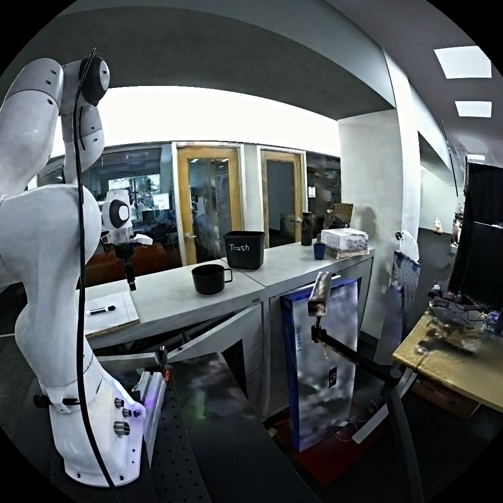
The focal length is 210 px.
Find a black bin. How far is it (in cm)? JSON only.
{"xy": [248, 258], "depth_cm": 97.9}
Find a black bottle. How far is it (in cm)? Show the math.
Location: (306, 231)
Edge pixels: (306, 246), (307, 211)
Size in pixels = √((307 - 306)² + (246 - 211)²) = 35 px
Real size ≈ 22.9 cm
Depth = focal length × real size / size in pixels = 210 × 22.9 / 35 = 137.4 cm
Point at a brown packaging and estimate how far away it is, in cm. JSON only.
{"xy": [355, 253], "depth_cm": 105.9}
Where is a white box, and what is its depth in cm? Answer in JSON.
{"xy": [347, 239], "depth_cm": 108.5}
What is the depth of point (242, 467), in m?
0.218
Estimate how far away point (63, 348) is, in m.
0.168
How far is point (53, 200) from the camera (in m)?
0.146
